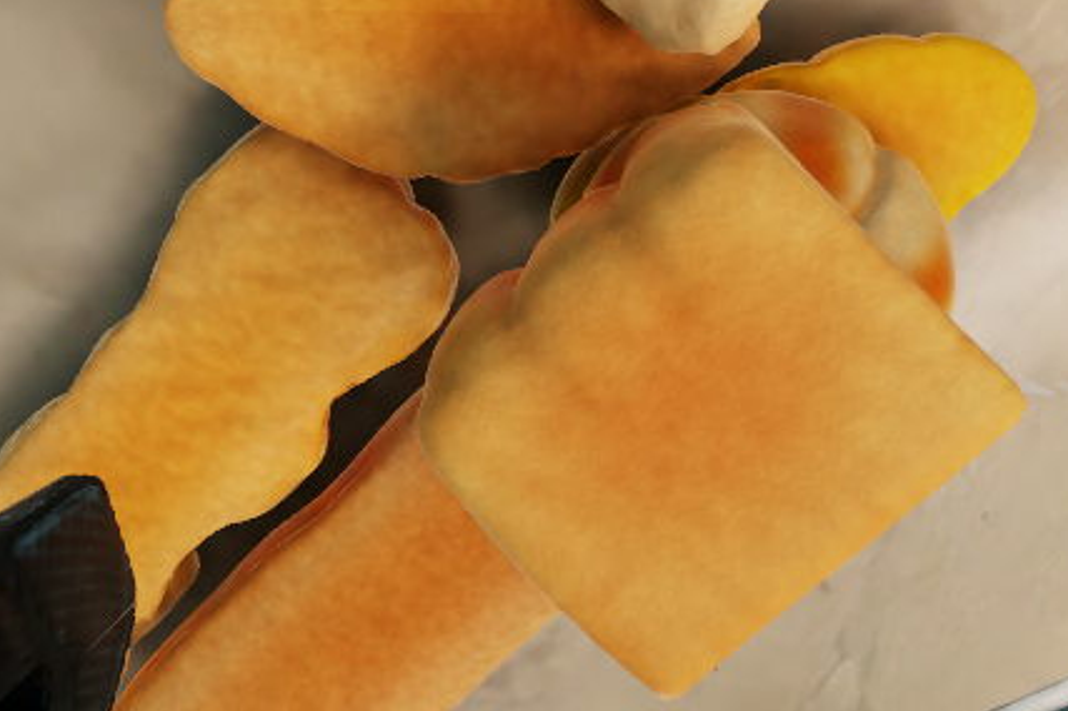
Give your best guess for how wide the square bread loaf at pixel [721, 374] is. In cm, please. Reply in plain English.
Roughly 8.4 cm.

